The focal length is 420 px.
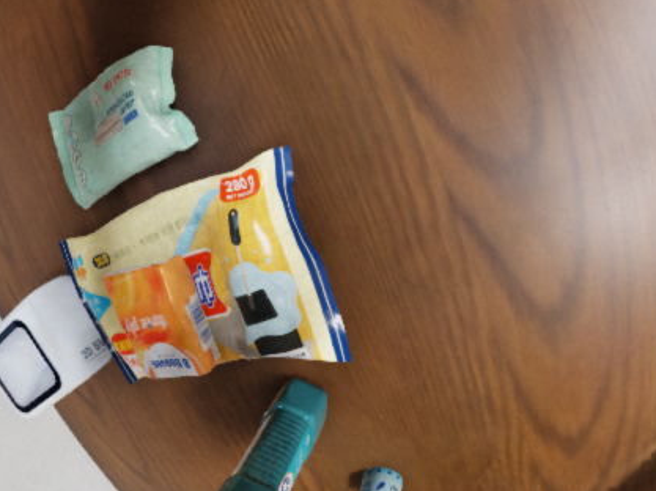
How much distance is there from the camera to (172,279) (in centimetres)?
22.0

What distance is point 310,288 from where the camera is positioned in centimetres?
23.2

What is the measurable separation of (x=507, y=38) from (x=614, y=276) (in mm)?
150

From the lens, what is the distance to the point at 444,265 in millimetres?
238

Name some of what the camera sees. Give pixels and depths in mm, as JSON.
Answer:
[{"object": "light teal wipes pack", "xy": [139, 101], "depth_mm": 227}, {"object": "blue green mouthwash bottle", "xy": [261, 474], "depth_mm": 207}, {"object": "orange tissue pack", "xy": [172, 302], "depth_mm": 220}]

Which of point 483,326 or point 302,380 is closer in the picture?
point 483,326

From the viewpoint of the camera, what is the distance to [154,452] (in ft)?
1.290

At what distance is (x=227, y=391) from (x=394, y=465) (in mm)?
150

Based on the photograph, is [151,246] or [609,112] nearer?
[609,112]

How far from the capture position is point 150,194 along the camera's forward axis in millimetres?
283

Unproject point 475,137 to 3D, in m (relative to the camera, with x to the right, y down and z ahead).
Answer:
(0.079, -0.059, 0.210)

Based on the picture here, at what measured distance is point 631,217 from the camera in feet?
0.638

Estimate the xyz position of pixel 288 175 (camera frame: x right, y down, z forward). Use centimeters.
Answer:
(-2.1, -3.7, 21.6)

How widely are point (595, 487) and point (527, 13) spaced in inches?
13.83

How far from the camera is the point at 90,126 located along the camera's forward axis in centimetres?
25.9

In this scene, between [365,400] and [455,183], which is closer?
[455,183]

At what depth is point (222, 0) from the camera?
224 millimetres

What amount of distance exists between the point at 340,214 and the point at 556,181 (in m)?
0.126
